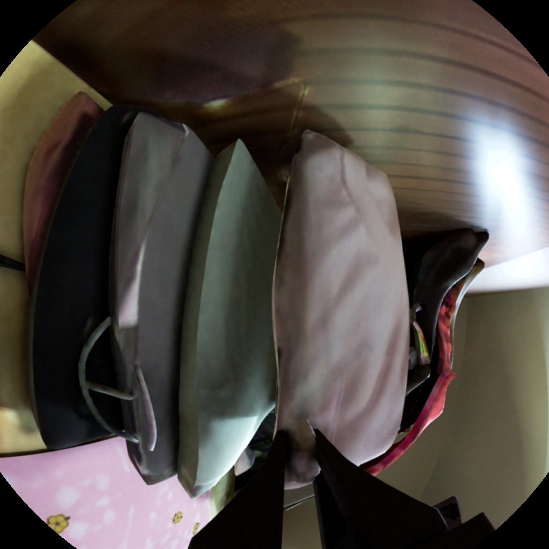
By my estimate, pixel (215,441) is 4in from the camera.
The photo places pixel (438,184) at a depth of 8in.
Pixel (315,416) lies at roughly 4in from the camera.
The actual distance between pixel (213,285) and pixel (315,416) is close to 3in.
